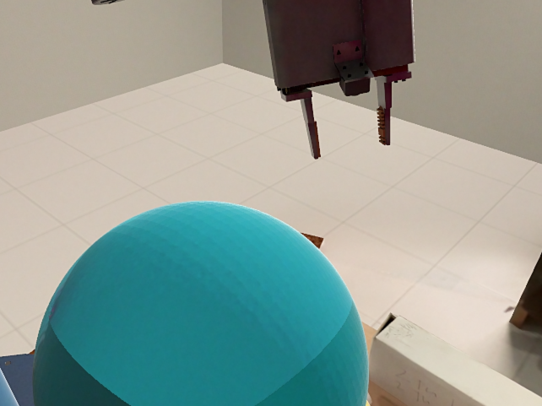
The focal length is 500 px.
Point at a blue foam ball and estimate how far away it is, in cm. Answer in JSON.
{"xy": [275, 353], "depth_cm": 9.3}
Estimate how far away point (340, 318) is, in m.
0.107
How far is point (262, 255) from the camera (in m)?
0.103
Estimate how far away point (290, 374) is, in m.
0.094
